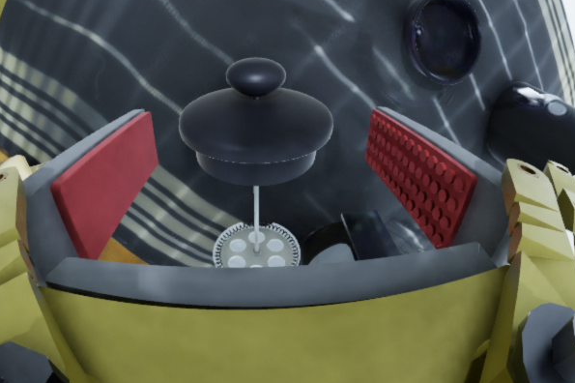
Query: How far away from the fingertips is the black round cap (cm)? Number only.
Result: 14.1
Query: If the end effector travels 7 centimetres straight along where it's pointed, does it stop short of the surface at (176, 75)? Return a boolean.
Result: False
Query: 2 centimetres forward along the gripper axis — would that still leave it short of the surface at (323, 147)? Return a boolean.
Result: True
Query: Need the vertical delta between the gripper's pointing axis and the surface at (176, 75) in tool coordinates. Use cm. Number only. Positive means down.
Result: -1.7
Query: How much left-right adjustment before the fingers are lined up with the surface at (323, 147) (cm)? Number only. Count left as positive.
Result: -4.4
